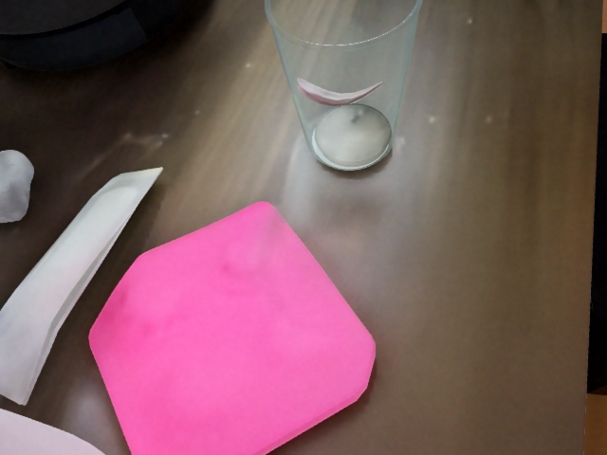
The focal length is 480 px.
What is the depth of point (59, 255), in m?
0.18
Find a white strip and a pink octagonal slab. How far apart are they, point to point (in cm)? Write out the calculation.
White strip: pixel (84, 250), depth: about 17.1 cm
Pink octagonal slab: pixel (270, 316), depth: about 15.9 cm
Gap across the image: about 7.0 cm
Depth gap = 17.1 - 15.9 = 1.2 cm
Distance = sqrt(gap across the image^2 + depth gap^2) = sqrt(7.0^2 + 1.2^2) = 7.1 cm
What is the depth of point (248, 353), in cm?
15.4
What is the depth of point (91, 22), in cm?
22.4
